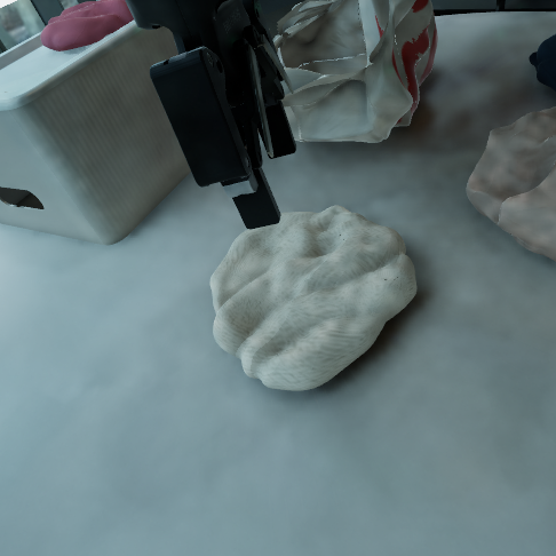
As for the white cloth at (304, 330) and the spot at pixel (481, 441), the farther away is the white cloth at (304, 330).
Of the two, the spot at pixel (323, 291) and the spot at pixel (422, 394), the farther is the spot at pixel (323, 291).
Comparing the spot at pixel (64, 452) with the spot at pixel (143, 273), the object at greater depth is the spot at pixel (143, 273).
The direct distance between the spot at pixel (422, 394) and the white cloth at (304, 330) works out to 3.3 inches.
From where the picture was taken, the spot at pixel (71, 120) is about 17.1 inches away.
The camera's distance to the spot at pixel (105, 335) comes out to 15.6 inches.
